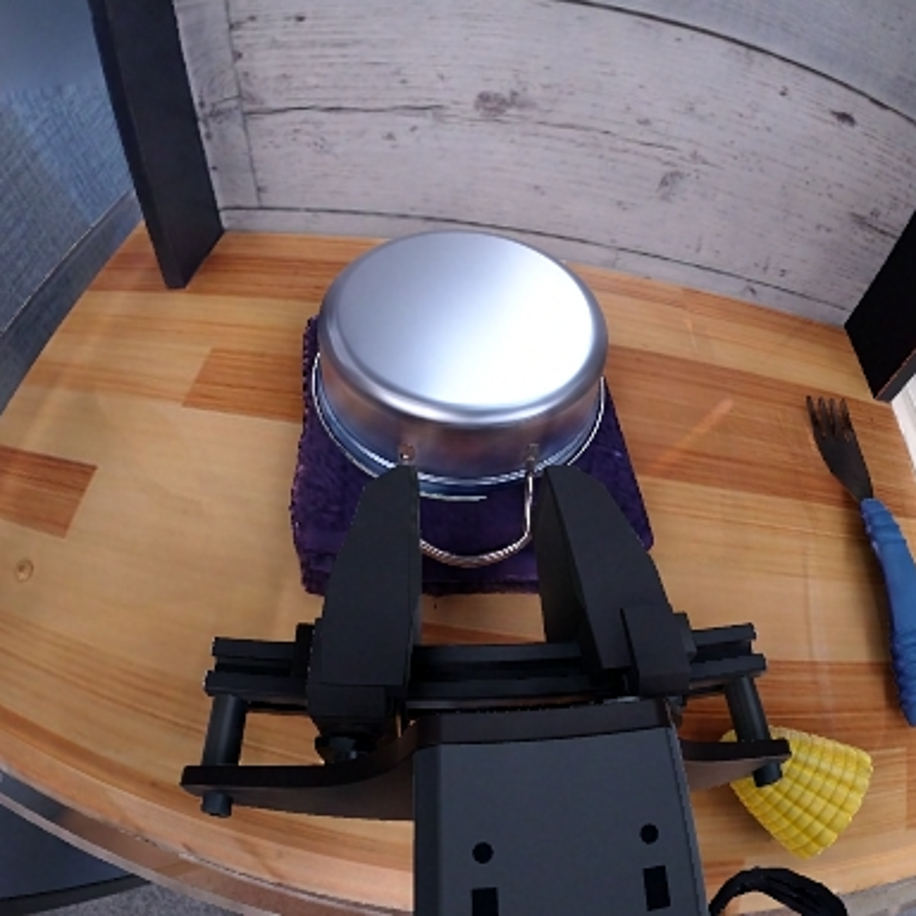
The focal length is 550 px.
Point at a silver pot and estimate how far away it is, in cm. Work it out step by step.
Position in the image: (480, 318)
Endpoints: (323, 298), (575, 460)
Span in the image = √((575 - 323)² + (460 - 298)²) = 300 px
True span ≈ 8.8 cm
Distance = focal length × true span / span in the image = 550 × 8.8 / 300 = 16.1 cm
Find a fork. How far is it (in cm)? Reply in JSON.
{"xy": [914, 676], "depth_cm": 11.7}
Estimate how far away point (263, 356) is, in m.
0.199
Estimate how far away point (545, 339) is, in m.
0.149
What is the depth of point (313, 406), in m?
0.172
